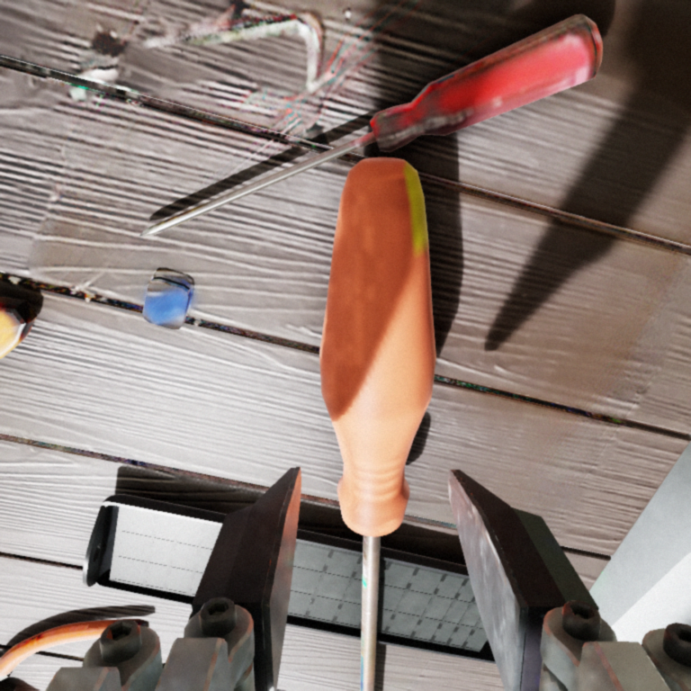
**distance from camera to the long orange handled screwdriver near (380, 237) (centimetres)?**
11.8

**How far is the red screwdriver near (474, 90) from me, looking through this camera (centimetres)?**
11.8

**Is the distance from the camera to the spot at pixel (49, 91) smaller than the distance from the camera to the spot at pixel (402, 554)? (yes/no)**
Yes

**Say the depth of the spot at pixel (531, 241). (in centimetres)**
14.7

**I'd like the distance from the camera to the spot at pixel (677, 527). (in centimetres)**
33.1

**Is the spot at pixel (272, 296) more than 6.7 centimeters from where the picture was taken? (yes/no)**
Yes

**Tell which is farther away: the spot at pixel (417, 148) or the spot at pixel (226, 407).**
spot at pixel (226, 407)

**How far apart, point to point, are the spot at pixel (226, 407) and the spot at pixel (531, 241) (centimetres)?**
10.3

